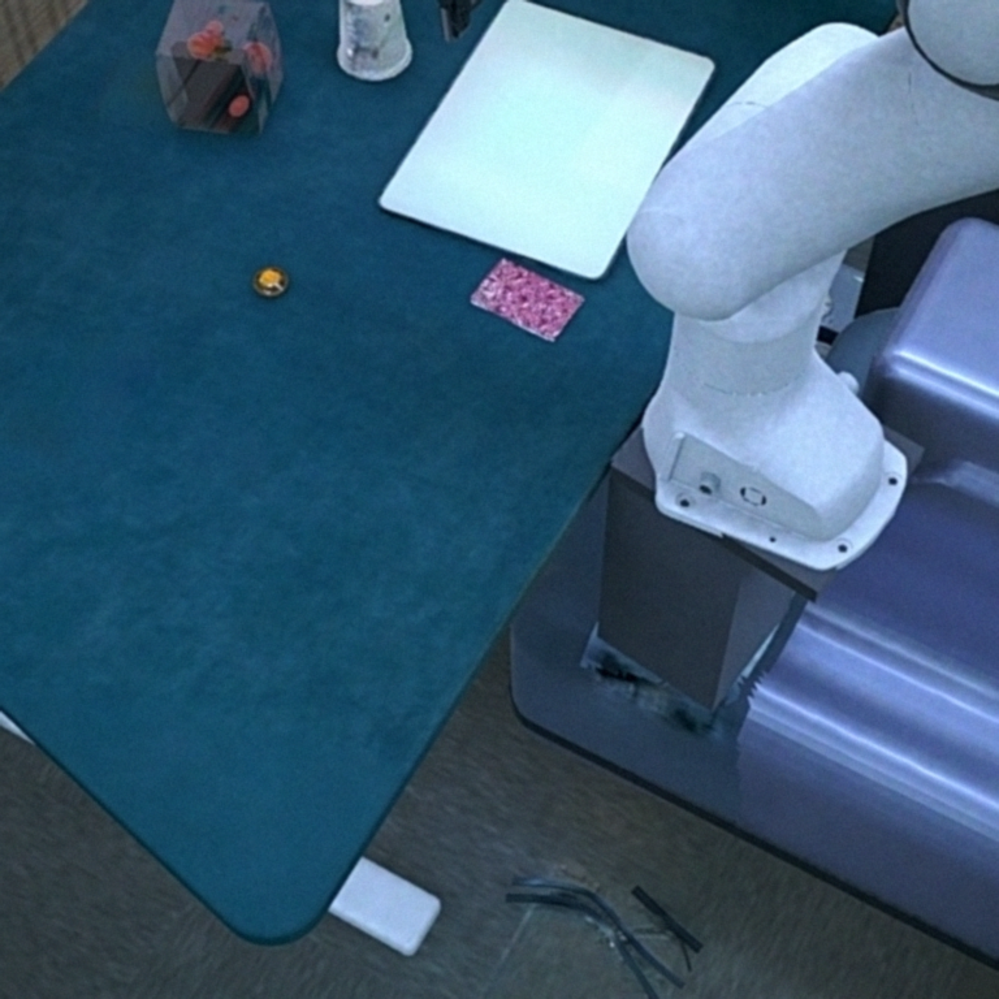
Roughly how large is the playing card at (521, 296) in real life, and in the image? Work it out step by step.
Actual span ≈ 8.7 cm
Endpoints: (485, 278), (568, 319)
Apparent span = √((568 - 485)² + (319 - 278)²) = 93 px
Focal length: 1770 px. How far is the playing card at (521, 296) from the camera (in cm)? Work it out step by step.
Depth = focal length × actual span / apparent span = 1770 × 8.7 / 93 = 165.6 cm
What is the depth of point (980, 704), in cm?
177.3
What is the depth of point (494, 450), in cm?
151.6
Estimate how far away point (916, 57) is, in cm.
102.6
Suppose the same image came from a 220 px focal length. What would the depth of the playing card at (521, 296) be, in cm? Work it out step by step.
Depth = focal length × actual span / apparent span = 220 × 8.7 / 93 = 20.6 cm
